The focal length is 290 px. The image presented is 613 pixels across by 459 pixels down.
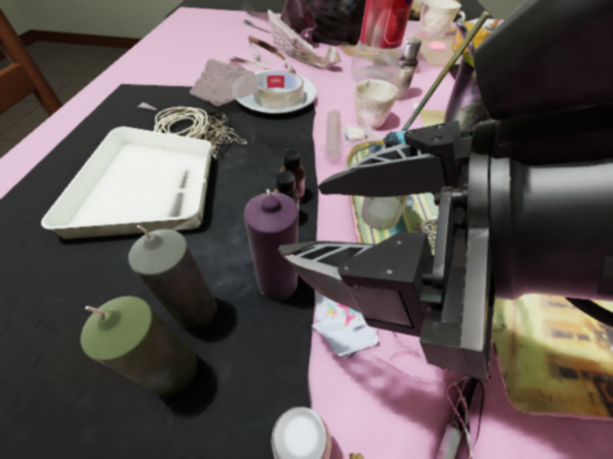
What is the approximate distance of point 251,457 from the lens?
0.688 ft

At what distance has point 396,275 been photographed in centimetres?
10.6

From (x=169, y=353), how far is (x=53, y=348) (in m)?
0.14

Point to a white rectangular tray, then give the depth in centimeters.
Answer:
[138, 188], 37.1 centimeters

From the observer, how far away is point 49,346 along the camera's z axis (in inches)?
9.91

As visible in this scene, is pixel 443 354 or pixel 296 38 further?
pixel 296 38

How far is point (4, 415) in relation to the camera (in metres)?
0.22

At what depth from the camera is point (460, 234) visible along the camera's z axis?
121mm

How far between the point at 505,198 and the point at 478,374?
59 millimetres

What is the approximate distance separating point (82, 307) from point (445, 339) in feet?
1.03

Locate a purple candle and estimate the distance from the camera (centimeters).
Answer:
(273, 228), 20.2 centimeters

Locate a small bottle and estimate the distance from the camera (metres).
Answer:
[400, 75], 0.506 metres

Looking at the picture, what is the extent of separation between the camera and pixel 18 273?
0.966ft

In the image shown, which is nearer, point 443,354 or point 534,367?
point 443,354

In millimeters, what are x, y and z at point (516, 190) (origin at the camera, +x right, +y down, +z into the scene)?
(71, -13, 99)

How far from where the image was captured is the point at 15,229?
0.33 m

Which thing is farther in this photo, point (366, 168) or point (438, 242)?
point (366, 168)

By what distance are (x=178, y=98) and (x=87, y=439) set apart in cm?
49.3

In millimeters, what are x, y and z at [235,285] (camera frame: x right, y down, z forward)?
(-71, 56, 294)

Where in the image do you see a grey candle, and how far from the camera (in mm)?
[170,256], 190 mm

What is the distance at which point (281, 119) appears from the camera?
19.09 inches
